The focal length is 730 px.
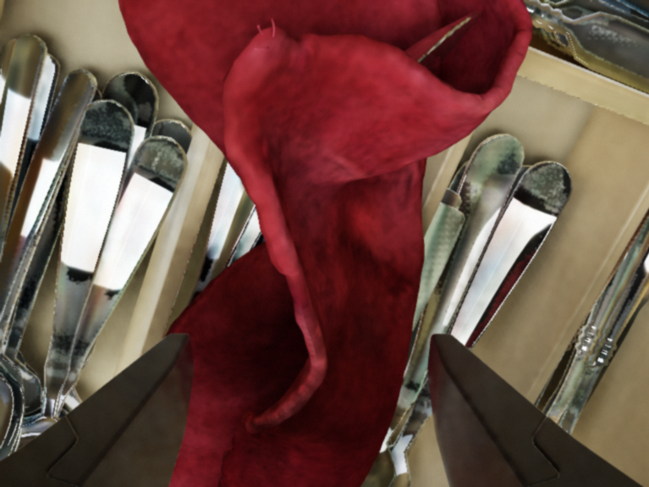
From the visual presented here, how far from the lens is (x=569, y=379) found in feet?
0.98

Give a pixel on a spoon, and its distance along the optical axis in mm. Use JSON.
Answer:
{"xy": [85, 205], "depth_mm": 227}

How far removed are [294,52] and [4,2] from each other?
136 mm

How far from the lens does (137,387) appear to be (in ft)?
0.40

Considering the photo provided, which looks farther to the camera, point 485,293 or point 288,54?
point 485,293

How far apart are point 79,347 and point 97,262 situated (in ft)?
0.10

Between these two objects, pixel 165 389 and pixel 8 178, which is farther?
pixel 8 178

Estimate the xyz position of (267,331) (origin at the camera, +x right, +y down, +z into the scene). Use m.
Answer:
(-0.017, 0.026, 0.215)

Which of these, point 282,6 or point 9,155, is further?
point 9,155

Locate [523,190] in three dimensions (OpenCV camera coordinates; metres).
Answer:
(0.073, -0.019, 0.265)

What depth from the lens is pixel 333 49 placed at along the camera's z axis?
0.442ft

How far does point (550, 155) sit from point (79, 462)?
0.22 meters

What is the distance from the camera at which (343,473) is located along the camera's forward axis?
21.6cm

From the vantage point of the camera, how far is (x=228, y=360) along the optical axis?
0.23m

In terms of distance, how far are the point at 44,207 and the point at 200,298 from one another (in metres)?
0.06

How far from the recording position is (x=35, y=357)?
0.28m

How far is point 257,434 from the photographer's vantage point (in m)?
0.21

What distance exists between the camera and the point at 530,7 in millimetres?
221
